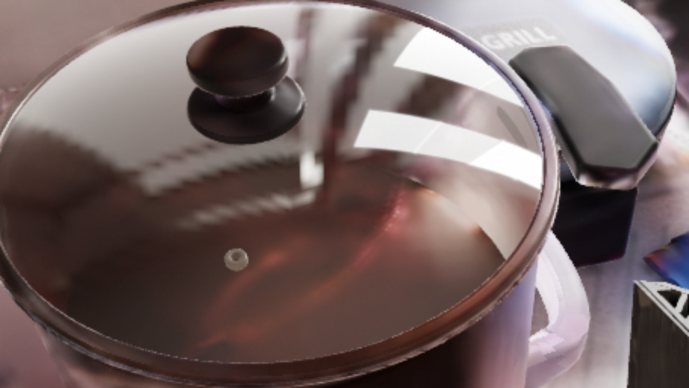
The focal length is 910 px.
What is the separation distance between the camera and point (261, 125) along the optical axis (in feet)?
1.33

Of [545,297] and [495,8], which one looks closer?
[545,297]

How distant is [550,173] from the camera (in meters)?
0.41

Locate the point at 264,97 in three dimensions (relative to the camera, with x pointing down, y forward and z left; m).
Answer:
(-0.044, 0.412, 0.037)

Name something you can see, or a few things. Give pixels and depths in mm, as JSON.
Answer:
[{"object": "cookware", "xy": [308, 190], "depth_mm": 388}]

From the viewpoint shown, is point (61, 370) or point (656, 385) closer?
point (656, 385)

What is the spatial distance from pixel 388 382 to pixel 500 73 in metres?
0.18

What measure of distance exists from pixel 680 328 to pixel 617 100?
36.2 cm

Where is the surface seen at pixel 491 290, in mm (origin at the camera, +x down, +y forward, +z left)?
(38, 365, -58)

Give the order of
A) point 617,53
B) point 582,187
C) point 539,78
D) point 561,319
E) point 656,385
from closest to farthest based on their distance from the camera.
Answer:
point 656,385, point 539,78, point 561,319, point 582,187, point 617,53

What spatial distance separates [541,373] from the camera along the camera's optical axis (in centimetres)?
54.7

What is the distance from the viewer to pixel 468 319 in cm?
35.7

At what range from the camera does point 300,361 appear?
1.128 ft

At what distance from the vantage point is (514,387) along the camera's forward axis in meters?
0.46

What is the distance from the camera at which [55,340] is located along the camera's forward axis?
1.289ft

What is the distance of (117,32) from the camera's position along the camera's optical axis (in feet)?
1.69

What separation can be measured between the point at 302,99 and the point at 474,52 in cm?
11.3

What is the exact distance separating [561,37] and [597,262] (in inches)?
6.96
